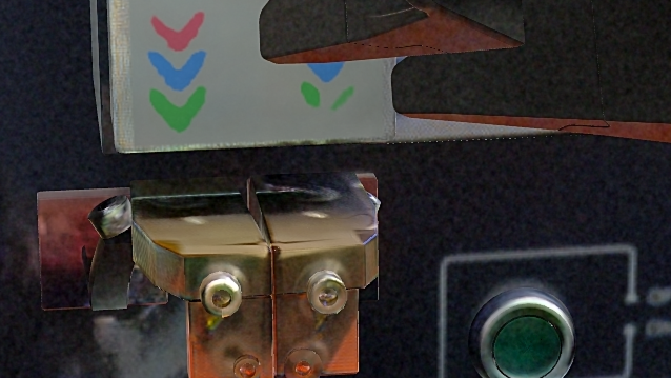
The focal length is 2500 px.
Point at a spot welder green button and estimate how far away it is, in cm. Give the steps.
Location: (516, 354)
Edges: (503, 324), (549, 370)
Span in the image = sqrt((549 - 503)**2 + (370 - 324)**2) = 65 px
Physical span ~ 2.1 cm
Distance = focal length * physical span / span in the image = 2500 * 2.1 / 65 = 80.8 cm
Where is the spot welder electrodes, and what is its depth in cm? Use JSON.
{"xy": [287, 266], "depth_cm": 59.5}
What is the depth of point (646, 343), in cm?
77.8
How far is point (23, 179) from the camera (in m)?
0.735
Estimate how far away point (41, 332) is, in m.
0.748
